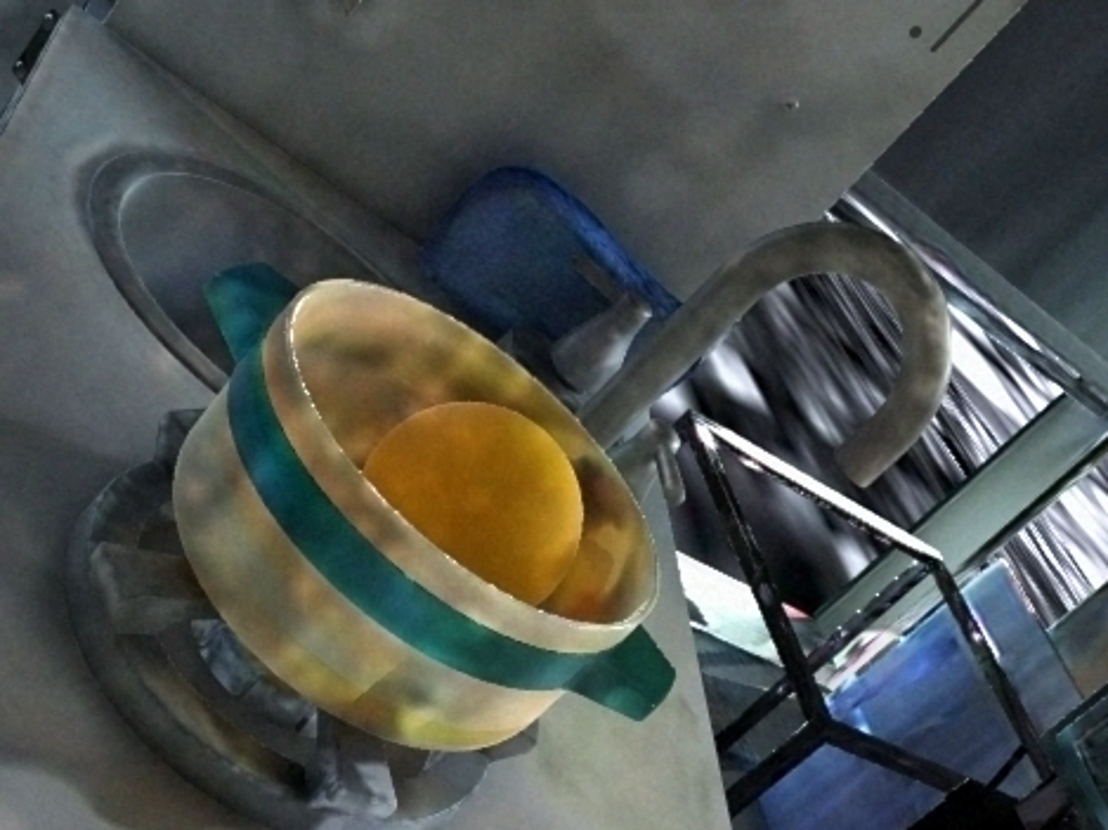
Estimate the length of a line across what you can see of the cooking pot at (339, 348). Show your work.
True span ≈ 13.2 cm
Edges: (175, 479), (656, 555)
Span in pixels = √((656 − 175)² + (555 − 479)²) = 487 px
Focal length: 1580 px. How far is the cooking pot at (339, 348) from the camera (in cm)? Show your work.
Distance = focal length × true span ÷ span in pixels = 1580 × 13.2 ÷ 487 = 42.8 cm
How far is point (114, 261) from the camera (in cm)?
51.5
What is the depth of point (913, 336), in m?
0.593
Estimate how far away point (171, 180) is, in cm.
58.7
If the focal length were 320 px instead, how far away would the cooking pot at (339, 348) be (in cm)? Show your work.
Distance = focal length × true span ÷ span in pixels = 320 × 13.2 ÷ 487 = 8.7 cm
